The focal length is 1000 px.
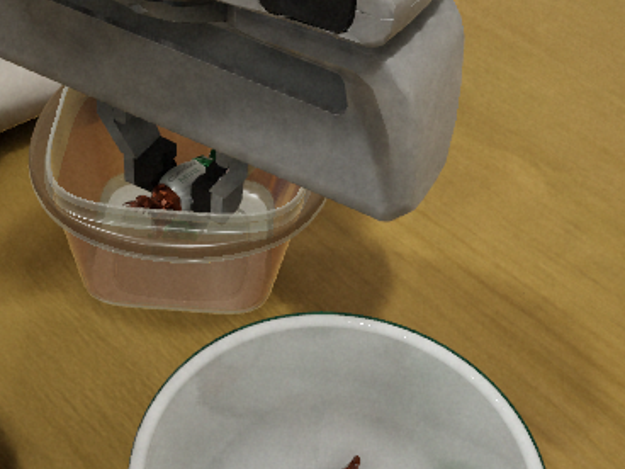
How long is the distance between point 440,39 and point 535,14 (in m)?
0.34

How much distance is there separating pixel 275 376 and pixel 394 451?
56 mm

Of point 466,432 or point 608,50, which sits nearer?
point 466,432

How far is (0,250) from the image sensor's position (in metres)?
0.45

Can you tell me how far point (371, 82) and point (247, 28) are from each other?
42 millimetres

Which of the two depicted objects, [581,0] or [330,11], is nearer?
[330,11]

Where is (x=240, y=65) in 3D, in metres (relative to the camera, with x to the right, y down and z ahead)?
(-0.024, -0.057, 0.334)

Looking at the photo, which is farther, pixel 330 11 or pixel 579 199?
pixel 579 199

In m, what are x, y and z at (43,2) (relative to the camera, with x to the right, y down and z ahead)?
(-0.097, -0.084, 0.357)

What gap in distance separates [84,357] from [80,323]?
0.060ft

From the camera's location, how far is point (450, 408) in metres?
0.33

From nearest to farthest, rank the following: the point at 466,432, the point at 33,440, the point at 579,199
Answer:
the point at 466,432 → the point at 33,440 → the point at 579,199

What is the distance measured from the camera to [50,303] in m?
0.43

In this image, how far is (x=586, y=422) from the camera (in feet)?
1.37

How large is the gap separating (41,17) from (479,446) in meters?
0.22

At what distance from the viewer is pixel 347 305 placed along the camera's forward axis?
1.470 feet

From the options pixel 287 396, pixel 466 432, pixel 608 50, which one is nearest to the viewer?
pixel 466 432

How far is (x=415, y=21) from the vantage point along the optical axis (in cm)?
30.9

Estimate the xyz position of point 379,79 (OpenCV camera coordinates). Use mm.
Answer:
(20, -46, 299)

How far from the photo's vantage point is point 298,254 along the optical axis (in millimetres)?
467

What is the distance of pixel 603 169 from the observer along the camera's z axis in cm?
53.1

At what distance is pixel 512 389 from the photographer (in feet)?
1.39

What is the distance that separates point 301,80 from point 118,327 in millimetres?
156
